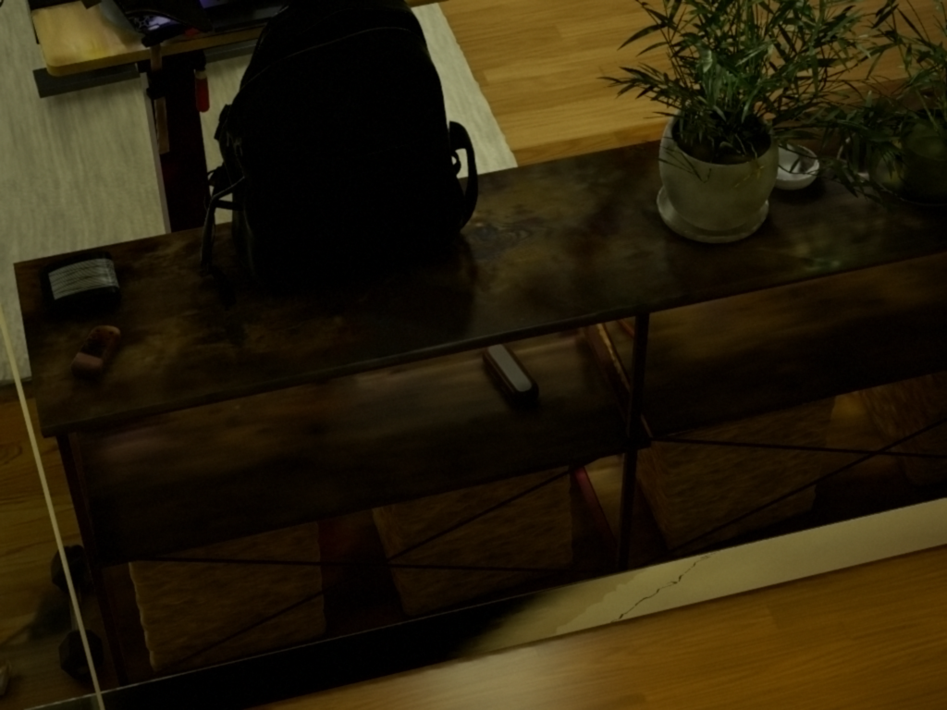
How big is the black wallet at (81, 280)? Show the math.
Physical size ≈ 11.1 cm
Edges: (40, 289), (115, 274)
Size in the image = sqrt((115 - 40)^2 + (289 - 274)^2) = 76 px
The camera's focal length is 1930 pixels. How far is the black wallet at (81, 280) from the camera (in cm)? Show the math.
Distance from the camera = focal length * physical size / size in the image = 1930 * 11.1 / 76 = 281.9 cm
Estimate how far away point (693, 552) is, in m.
3.372
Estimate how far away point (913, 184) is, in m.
2.976
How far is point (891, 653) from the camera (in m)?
3.345
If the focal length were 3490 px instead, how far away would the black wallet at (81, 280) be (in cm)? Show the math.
Distance from the camera = focal length * physical size / size in the image = 3490 * 11.1 / 76 = 509.7 cm
